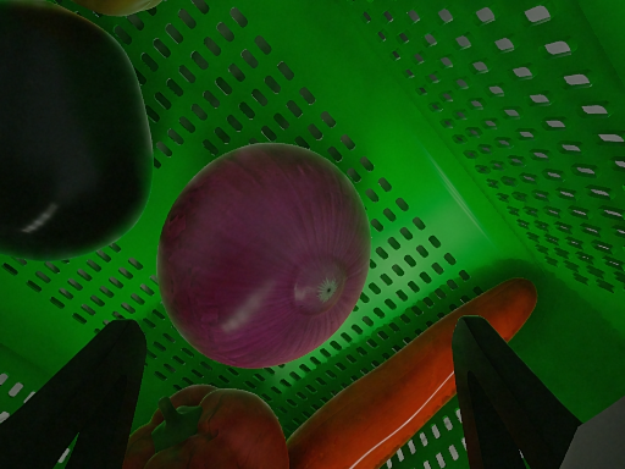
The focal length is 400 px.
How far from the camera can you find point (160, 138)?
0.151 m

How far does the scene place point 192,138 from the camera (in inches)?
5.97

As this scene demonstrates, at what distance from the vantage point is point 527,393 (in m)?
0.082

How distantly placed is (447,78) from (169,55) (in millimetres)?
99

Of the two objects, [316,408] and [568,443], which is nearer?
[568,443]

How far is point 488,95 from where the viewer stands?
98 mm

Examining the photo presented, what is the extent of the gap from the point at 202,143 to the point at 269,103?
3.0 centimetres

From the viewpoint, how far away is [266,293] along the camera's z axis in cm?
10.9

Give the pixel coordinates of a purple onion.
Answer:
(278, 275)

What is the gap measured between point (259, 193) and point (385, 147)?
0.068 meters

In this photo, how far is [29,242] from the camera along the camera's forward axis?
0.107 meters

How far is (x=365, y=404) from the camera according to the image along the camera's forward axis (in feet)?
0.575

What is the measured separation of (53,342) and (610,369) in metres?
0.235

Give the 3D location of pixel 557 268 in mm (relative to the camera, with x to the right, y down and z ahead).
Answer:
(96, 13, 157)

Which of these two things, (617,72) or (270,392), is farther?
(270,392)

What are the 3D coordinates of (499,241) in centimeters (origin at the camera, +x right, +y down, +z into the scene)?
(8.1, 0.3, 17.2)

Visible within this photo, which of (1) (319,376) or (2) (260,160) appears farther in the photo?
(1) (319,376)

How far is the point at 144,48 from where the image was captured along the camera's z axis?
0.139 metres
